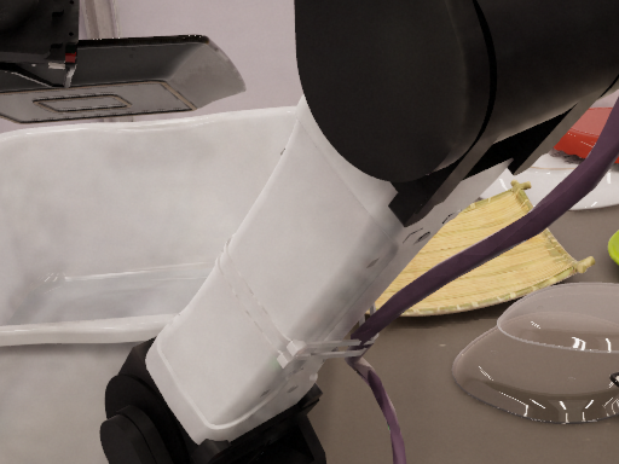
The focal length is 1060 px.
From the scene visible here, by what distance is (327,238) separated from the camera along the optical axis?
0.36 metres

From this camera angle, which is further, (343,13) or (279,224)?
(279,224)

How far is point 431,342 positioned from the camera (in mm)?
821

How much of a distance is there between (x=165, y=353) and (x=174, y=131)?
1.685 ft

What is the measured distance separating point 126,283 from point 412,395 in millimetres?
346

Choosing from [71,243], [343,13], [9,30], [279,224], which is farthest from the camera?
[71,243]

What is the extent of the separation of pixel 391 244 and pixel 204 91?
0.45 m

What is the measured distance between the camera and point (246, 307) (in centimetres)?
40.8

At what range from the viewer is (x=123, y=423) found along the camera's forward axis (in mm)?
475

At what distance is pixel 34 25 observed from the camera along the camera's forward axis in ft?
1.91

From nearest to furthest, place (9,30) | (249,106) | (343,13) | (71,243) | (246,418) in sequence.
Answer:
(343,13), (246,418), (9,30), (71,243), (249,106)

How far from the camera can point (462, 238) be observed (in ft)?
3.22

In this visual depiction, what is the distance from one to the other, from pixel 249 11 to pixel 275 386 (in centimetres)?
84.9

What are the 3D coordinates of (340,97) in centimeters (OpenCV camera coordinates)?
(0.9, -3.8, 29.8)

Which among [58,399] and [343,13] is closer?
[343,13]

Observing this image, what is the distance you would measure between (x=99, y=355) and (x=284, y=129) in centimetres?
39.8

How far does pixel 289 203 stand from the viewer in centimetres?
36.7

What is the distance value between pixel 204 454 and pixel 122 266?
1.840ft

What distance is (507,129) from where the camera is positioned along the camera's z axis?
293 millimetres

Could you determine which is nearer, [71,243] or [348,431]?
[348,431]

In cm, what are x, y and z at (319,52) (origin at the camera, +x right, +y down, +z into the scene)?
(0.3, -5.1, 29.8)

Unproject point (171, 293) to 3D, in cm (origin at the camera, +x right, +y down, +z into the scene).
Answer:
(-12.4, 5.5, 95.5)

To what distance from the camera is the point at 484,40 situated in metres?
0.27
